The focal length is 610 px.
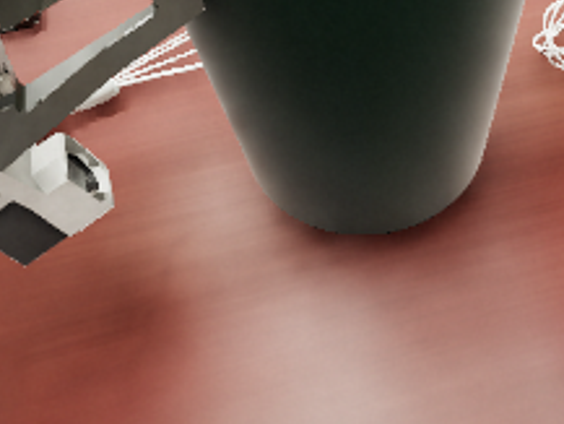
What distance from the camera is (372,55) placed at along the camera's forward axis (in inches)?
8.09

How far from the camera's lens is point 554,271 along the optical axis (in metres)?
0.315

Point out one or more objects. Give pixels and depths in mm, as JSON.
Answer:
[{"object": "white whisk", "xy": [102, 97], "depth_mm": 419}]

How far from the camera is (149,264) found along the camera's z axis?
0.369 m

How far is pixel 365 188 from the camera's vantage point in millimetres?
292

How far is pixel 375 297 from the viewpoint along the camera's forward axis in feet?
1.084

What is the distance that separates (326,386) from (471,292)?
8.9cm

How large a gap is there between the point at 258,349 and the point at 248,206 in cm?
8.6

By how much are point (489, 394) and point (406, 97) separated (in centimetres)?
15.7

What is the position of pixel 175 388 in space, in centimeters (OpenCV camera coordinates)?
(-5.0, 8.7, 33.1)

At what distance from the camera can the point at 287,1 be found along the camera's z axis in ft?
0.616

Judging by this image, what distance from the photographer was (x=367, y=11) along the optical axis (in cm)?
18.6

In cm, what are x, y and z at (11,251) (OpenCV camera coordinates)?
(-10.7, 1.4, 27.8)

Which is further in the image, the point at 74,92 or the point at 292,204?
the point at 292,204

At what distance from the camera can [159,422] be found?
32.4 cm

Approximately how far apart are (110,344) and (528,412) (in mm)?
216
